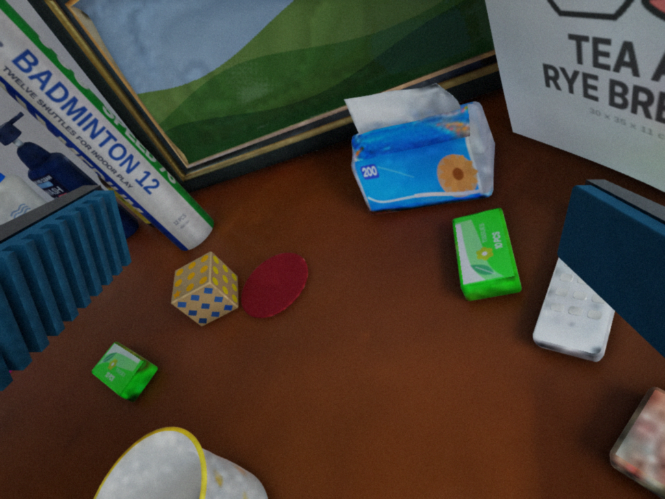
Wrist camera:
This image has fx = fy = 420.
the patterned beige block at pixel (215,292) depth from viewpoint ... 47.1 cm
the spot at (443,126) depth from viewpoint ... 40.9 cm
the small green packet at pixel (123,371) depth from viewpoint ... 48.8 cm
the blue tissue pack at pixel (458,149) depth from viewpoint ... 40.0 cm
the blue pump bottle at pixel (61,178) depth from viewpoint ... 66.0 cm
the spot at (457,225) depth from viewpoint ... 39.3 cm
